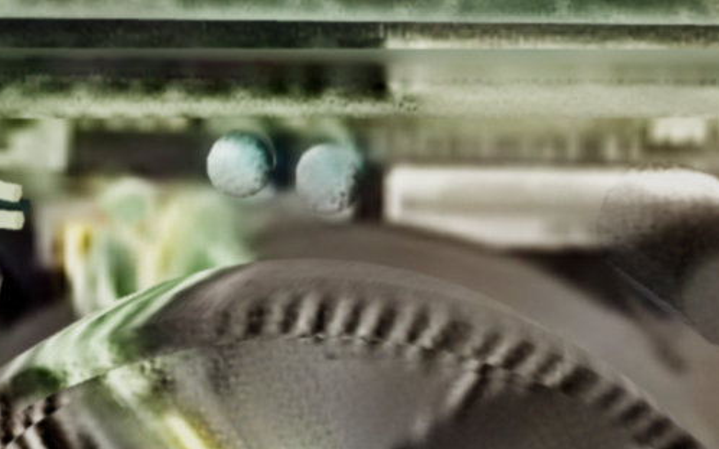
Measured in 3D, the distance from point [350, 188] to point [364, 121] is 10 millimeters.
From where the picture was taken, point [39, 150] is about 97 millimeters away.
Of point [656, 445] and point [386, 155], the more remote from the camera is point [386, 155].
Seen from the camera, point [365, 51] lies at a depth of 91 millimeters.
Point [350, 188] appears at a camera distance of 92 millimeters.
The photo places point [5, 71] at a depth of 90 millimeters.
